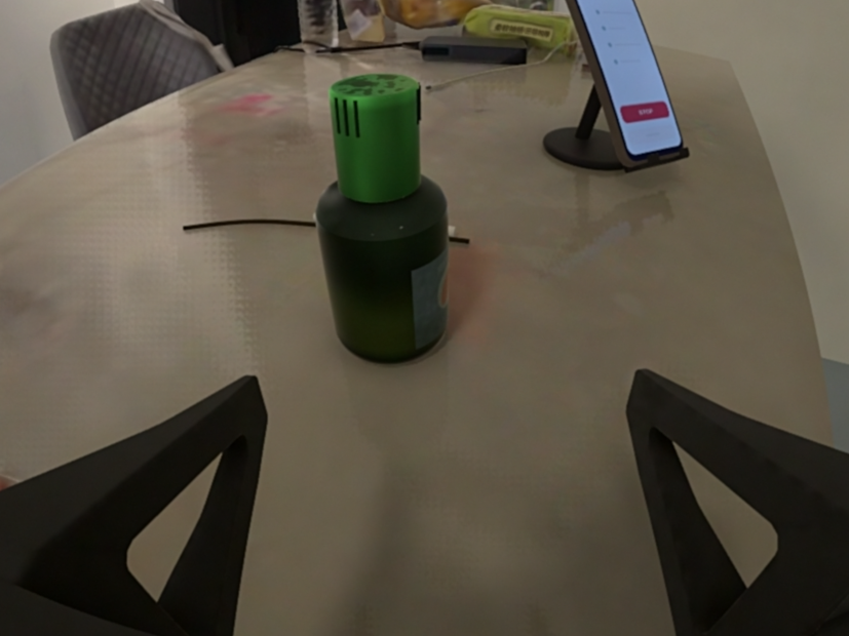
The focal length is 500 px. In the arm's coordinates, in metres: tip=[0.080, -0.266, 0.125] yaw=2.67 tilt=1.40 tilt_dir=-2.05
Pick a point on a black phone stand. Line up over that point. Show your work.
Black phone stand: at (601, 156)
Where the gripper would land: (448, 548)
Offset right in the image ≈ 0.149 m
Offset up in the image ≈ 0.337 m
Image right, in the arm's axes = (cos(yaw), sin(yaw)) = (cos(2.67), sin(2.67)) = (-0.891, 0.454)
Image up, in the arm's axes = (-sin(yaw), cos(yaw)) = (-0.454, -0.891)
Move = offset right * image right + offset up * image up = 0.149 * (-0.891, 0.454) + 0.337 * (-0.454, -0.891) = (-0.286, -0.233) m
New position = tip + move = (0.080, -0.266) + (-0.286, -0.233) = (-0.206, -0.499) m
Distance to move = sqrt((-0.286)^2 + (-0.233)^2) = 0.369 m
Already lined up (within 0.02 m)? 0.369 >= 0.02, so no
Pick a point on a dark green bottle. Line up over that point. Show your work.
Dark green bottle: at (403, 240)
Where the gripper would land: (448, 548)
Offset right in the image ≈ -0.016 m
Offset up in the image ≈ 0.096 m
Image right, in the arm's axes = (cos(yaw), sin(yaw)) = (cos(2.67), sin(2.67)) = (-0.891, 0.454)
Image up, in the arm's axes = (-sin(yaw), cos(yaw)) = (-0.454, -0.891)
Move = offset right * image right + offset up * image up = -0.016 * (-0.891, 0.454) + 0.096 * (-0.454, -0.891) = (-0.029, -0.093) m
New position = tip + move = (0.080, -0.266) + (-0.029, -0.093) = (0.051, -0.359) m
Distance to move = sqrt((-0.029)^2 + (-0.093)^2) = 0.097 m
Already lined up (within 0.02 m)? 0.097 >= 0.02, so no
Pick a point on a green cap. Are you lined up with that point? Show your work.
Green cap: at (364, 117)
Where the gripper would land: (448, 548)
Offset right in the image ≈ -0.029 m
Offset up in the image ≈ 0.107 m
Image right, in the arm's axes = (cos(yaw), sin(yaw)) = (cos(2.67), sin(2.67)) = (-0.891, 0.454)
Image up, in the arm's axes = (-sin(yaw), cos(yaw)) = (-0.454, -0.891)
Move = offset right * image right + offset up * image up = -0.029 * (-0.891, 0.454) + 0.107 * (-0.454, -0.891) = (-0.023, -0.109) m
New position = tip + move = (0.080, -0.266) + (-0.023, -0.109) = (0.057, -0.375) m
Distance to move = sqrt((-0.023)^2 + (-0.109)^2) = 0.111 m
Lined up (within 0.02 m)? 0.111 >= 0.02, so no
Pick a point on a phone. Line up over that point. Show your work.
Phone: at (612, 57)
Where the gripper would land: (448, 548)
Offset right in the image ≈ 0.146 m
Offset up in the image ≈ 0.334 m
Image right, in the arm's axes = (cos(yaw), sin(yaw)) = (cos(2.67), sin(2.67)) = (-0.891, 0.454)
Image up, in the arm's axes = (-sin(yaw), cos(yaw)) = (-0.454, -0.891)
Move = offset right * image right + offset up * image up = 0.146 * (-0.891, 0.454) + 0.334 * (-0.454, -0.891) = (-0.282, -0.231) m
New position = tip + move = (0.080, -0.266) + (-0.282, -0.231) = (-0.202, -0.497) m
Distance to move = sqrt((-0.282)^2 + (-0.231)^2) = 0.365 m
Already lined up (within 0.02 m)? 0.365 >= 0.02, so no
